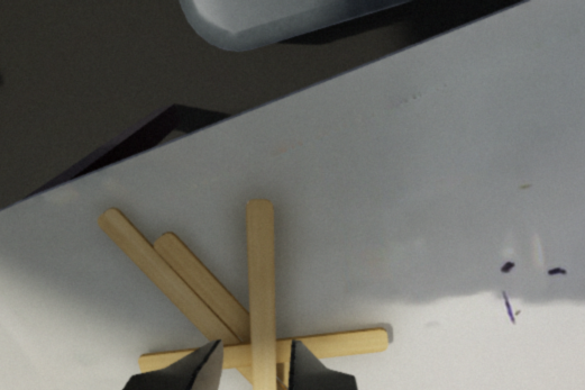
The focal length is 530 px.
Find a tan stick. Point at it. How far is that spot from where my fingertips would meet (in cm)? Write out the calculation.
Where the fingertips would meet: at (257, 348), depth ≈ 14.0 cm
Tan stick: at (363, 338), depth ≈ 18.6 cm
Ahead = object depth - fingertip depth = 18.6 - 14.0 = 4.6 cm
Right of the fingertips ≈ 3.4 cm
Down from the fingertips ≈ 0.3 cm
Distance = √(ahead² + right² + down²) = √(4.6² + 3.4² + 0.3²) = 5.7 cm
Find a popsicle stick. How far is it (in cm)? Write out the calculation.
Position in the image: (147, 253)
Opposite edges: (104, 212), (229, 343)
Apparent size = √((229 - 104)² + (343 - 212)²) = 181 px
Actual size ≈ 6.2 cm
Distance = focal length · actual size / apparent size = 530 · 6.2 / 181 = 18.2 cm
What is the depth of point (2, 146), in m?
0.858
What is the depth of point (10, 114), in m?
0.836
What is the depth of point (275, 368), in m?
0.188
